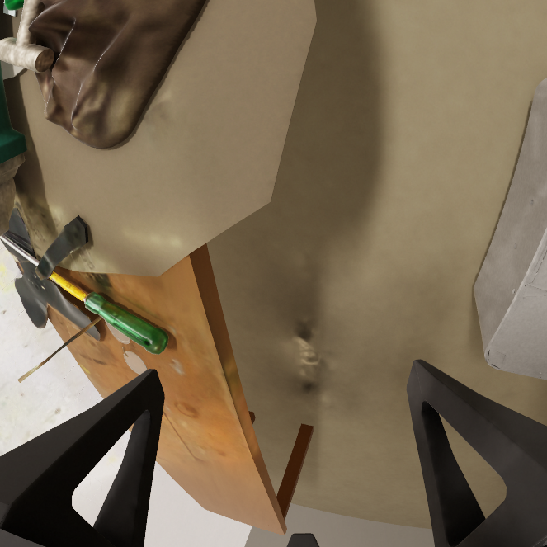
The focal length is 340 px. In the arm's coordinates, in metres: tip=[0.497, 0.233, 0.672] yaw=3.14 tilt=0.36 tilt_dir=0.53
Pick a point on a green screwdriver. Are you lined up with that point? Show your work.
Green screwdriver: pixel (154, 339)
Where the gripper would land: (383, 114)
Gap right in the image ≈ -0.188 m
Gap up in the image ≈ -0.161 m
Image right, in the arm's axes = (cos(yaw), sin(yaw)) = (cos(3.14), sin(3.14)) = (-1.000, 0.002)
Image up, in the arm's axes = (-sin(yaw), cos(yaw)) = (-0.002, -1.000)
Move = gap right · image right + gap up · image up = -0.188 · (-1.000, 0.002) + (-0.161) · (-0.002, -1.000) = (0.188, 0.161) m
New position = tip + move = (0.497, 0.233) + (0.188, 0.161) = (0.685, 0.394) m
Length of the move = √(0.188² + 0.161²) = 0.248 m
Lined up (within 0.02 m)? 0.248 ≥ 0.02, so no
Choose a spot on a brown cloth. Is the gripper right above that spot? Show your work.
Brown cloth: pixel (95, 17)
Where the gripper would land: (383, 114)
Gap right in the image ≈ -0.154 m
Gap up in the image ≈ 0.143 m
Image right, in the arm's axes = (cos(yaw), sin(yaw)) = (cos(3.14), sin(3.14)) = (-1.000, 0.002)
Image up, in the arm's axes = (-sin(yaw), cos(yaw)) = (-0.002, -1.000)
Move = gap right · image right + gap up · image up = -0.154 · (-1.000, 0.002) + 0.143 · (-0.002, -1.000) = (0.154, -0.143) m
New position = tip + move = (0.497, 0.233) + (0.154, -0.143) = (0.651, 0.090) m
Length of the move = √(0.154² + (-0.143)²) = 0.210 m
Lined up (within 0.02 m)? 0.210 ≥ 0.02, so no
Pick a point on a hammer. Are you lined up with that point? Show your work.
Hammer: pixel (25, 41)
Where the gripper would land: (383, 114)
Gap right in the image ≈ -0.229 m
Gap up in the image ≈ 0.150 m
Image right, in the arm's axes = (cos(yaw), sin(yaw)) = (cos(3.14), sin(3.14)) = (-1.000, 0.002)
Image up, in the arm's axes = (-sin(yaw), cos(yaw)) = (-0.002, -1.000)
Move = gap right · image right + gap up · image up = -0.229 · (-1.000, 0.002) + 0.150 · (-0.002, -1.000) = (0.229, -0.150) m
New position = tip + move = (0.497, 0.233) + (0.229, -0.150) = (0.726, 0.083) m
Length of the move = √(0.229² + (-0.150)²) = 0.274 m
Lined up (within 0.02 m)? 0.274 ≥ 0.02, so no
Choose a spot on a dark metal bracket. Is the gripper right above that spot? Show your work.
Dark metal bracket: pixel (72, 233)
Where the gripper would land: (383, 114)
Gap right in the image ≈ -0.272 m
Gap up in the image ≈ -0.042 m
Image right, in the arm's axes = (cos(yaw), sin(yaw)) = (cos(3.14), sin(3.14)) = (-1.000, 0.002)
Image up, in the arm's axes = (-sin(yaw), cos(yaw)) = (-0.002, -1.000)
Move = gap right · image right + gap up · image up = -0.272 · (-1.000, 0.002) + (-0.042) · (-0.002, -1.000) = (0.272, 0.041) m
New position = tip + move = (0.497, 0.233) + (0.272, 0.041) = (0.769, 0.274) m
Length of the move = √(0.272² + 0.041²) = 0.275 m
Lined up (within 0.02 m)? 0.275 ≥ 0.02, so no
